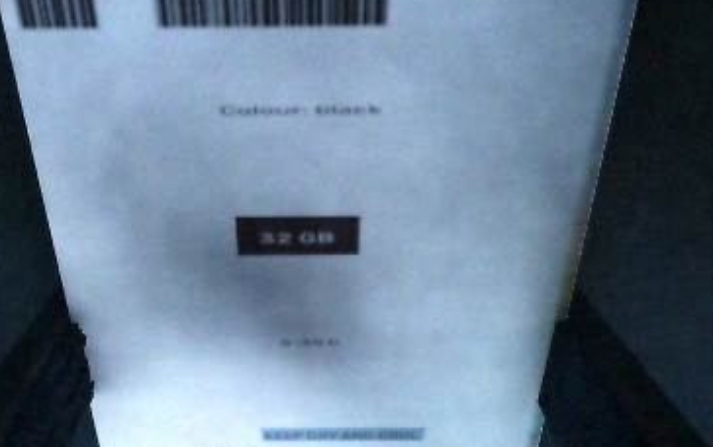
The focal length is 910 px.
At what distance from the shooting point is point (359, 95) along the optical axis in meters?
0.134

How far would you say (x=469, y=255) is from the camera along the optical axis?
6.04 inches

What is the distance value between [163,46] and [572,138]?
62mm

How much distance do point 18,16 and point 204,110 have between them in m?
0.029

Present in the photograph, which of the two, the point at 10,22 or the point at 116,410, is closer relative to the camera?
the point at 10,22

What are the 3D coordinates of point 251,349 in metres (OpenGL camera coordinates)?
(-0.019, -0.023, -0.165)

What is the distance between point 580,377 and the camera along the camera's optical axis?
0.149m

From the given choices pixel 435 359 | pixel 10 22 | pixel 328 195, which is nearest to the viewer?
pixel 10 22

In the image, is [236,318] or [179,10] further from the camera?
[236,318]

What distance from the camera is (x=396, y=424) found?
0.179 metres

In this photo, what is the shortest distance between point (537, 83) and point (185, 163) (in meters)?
0.054

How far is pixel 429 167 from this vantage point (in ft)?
0.467

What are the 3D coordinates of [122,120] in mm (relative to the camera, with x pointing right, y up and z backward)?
(-35, 15, -135)

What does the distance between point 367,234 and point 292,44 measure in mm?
36

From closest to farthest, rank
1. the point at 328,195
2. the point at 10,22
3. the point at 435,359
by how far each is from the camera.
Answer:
the point at 10,22
the point at 328,195
the point at 435,359

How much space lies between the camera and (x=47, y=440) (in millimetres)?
140

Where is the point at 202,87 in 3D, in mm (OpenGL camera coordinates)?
(-22, 20, -132)

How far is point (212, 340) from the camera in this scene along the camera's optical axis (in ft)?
0.535

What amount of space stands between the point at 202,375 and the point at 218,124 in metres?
0.055

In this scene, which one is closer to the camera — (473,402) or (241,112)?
(241,112)

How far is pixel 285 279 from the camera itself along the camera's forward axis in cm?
15.5

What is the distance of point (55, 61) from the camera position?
0.128 metres

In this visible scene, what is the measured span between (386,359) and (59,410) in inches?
2.29
